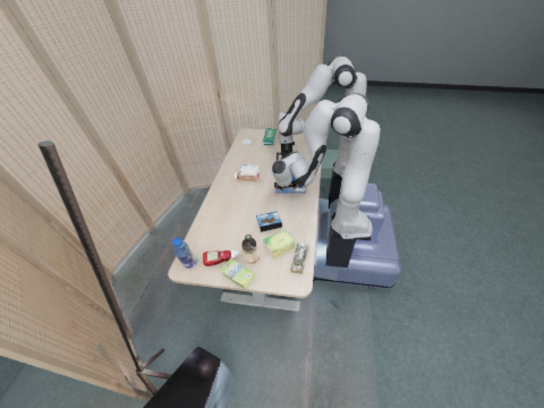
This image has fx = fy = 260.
As far as I can tell, the blue cookie package seen at 268,224 is 1.4 m from the camera.
The z-distance from the camera to the red ketchup bottle seen at 215,258 is 1.3 m.
The Euclidean distance from the spot at pixel 31,224 to the blue bottle seen at 180,252 measures 0.8 m.
The straight-line distance between the green tissue pack seen at 286,244 and the spot at pixel 275,286 is 0.2 m.
In camera coordinates, the blue bottle seen at 180,252 has a depth of 1.2 m.
Measured in 3D, the distance from the blue cookie package seen at 268,224 to the red ketchup bottle seen at 215,258 is 0.3 m.
Between the green flat package seen at 235,271 and the spot at pixel 149,32, the one lying at greater depth is the spot at pixel 149,32.
From where the picture was taken, the dark bottle seen at 251,248 is about 1.2 m away.
